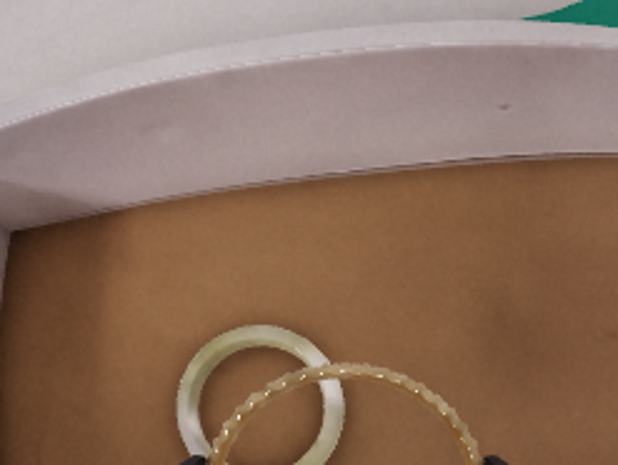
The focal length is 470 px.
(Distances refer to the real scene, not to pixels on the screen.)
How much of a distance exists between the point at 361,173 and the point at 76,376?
19.9 centimetres

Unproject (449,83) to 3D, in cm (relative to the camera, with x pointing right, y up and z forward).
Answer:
(6.3, 6.9, 20.0)

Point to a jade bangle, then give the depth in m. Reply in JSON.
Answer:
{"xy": [311, 356], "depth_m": 0.209}

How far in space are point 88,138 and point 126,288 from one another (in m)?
0.09

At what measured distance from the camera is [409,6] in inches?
13.66

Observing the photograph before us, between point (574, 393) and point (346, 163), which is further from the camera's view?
point (346, 163)

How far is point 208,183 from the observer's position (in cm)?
26.2

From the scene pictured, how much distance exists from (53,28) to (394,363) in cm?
42.2

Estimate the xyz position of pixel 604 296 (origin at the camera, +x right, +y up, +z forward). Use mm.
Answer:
(165, -34, 224)

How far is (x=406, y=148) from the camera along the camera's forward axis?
9.74 inches

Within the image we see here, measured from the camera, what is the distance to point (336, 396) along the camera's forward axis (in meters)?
0.20

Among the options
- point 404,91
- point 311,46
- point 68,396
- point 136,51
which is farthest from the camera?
point 136,51

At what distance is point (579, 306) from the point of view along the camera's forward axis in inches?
8.80

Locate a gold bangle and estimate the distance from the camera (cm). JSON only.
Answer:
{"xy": [251, 403], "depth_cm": 10.4}

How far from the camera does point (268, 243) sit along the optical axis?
0.25 metres

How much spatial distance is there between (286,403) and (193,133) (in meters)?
0.14

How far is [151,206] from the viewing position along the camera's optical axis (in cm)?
27.1

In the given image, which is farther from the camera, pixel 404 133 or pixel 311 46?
pixel 404 133

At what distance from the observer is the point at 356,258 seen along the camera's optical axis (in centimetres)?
24.6
